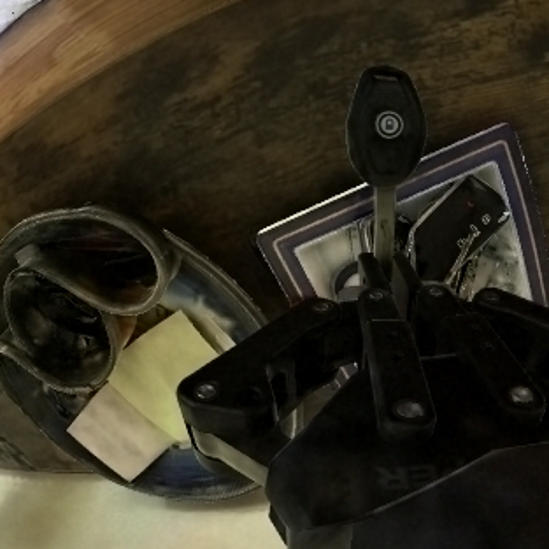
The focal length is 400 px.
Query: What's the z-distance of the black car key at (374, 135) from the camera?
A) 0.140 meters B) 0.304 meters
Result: A) 0.140 meters
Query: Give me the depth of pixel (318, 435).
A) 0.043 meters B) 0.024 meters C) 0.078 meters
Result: C) 0.078 meters
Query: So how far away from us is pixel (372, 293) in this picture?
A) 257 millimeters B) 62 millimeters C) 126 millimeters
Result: C) 126 millimeters
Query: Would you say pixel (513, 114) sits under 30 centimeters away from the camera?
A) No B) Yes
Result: B) Yes
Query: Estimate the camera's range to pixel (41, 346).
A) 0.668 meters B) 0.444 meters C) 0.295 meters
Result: C) 0.295 meters
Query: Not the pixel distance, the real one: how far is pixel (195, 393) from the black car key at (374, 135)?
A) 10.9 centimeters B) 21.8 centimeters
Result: A) 10.9 centimeters
